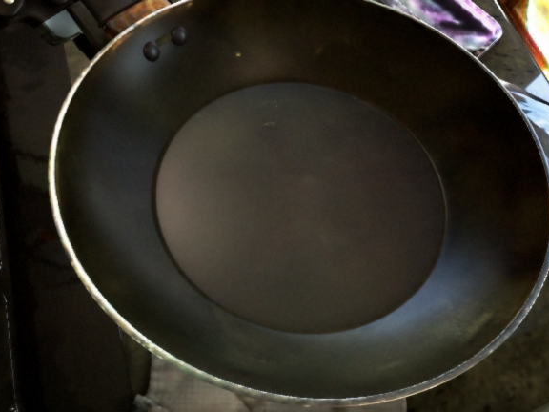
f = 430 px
Given point (x=91, y=82) and the frying pan near (x=323, y=141), the farther one from the lens is the frying pan near (x=323, y=141).
Of point (x=456, y=254) and point (x=547, y=287), the more distant from the viewpoint is point (x=547, y=287).
In the comparison between point (x=548, y=49) and point (x=325, y=66), the closer to the camera is point (x=325, y=66).
distance from the frying pan near (x=323, y=141) to point (x=91, y=82) is roughly 0.110m
A straight line from point (x=547, y=287) to point (x=456, y=254) would be 0.309m long.
In the real scene, point (x=548, y=49) and point (x=209, y=261) are separated by 2.000m, point to point.
